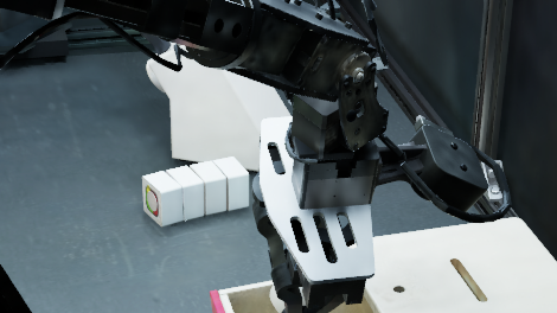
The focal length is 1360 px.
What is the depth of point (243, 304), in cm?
99.6
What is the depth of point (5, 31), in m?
1.493
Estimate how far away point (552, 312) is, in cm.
95.1
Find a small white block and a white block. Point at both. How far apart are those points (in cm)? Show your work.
Small white block: pixel (157, 189), depth ≈ 121.6 cm
White block: pixel (218, 187), depth ≈ 124.2 cm
Difference across the image ≈ 5.2 cm
Depth difference = 124.2 - 121.6 = 2.6 cm
Distance = √(difference across the image² + depth difference²) = √(5.2² + 2.6²) = 5.8 cm
